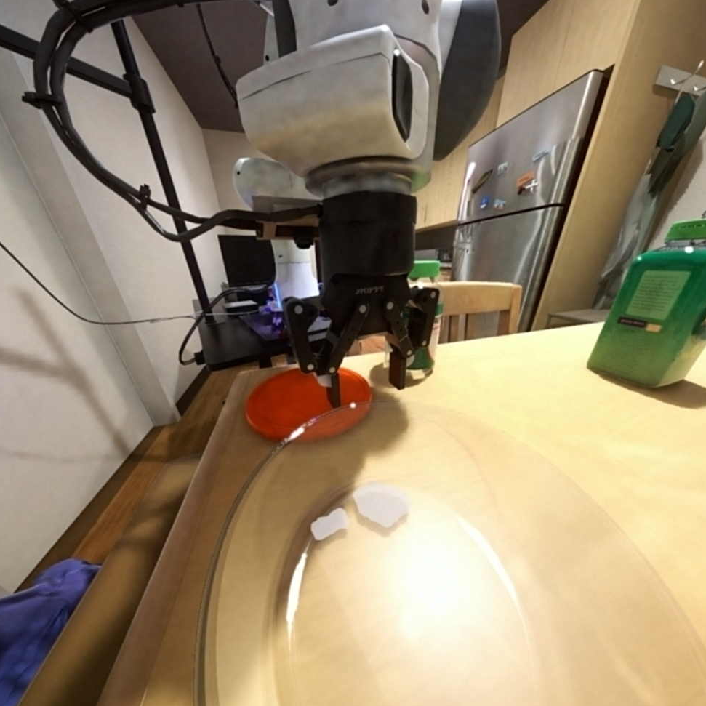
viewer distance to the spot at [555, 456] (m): 0.192
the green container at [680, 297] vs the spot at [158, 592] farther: green container at [680, 297]
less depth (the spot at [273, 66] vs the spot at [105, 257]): spot at [273, 66]
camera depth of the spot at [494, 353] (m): 0.407
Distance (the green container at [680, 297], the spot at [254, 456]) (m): 0.497
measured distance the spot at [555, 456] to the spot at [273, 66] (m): 0.307
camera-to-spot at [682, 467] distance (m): 0.178
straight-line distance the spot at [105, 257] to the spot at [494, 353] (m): 1.636
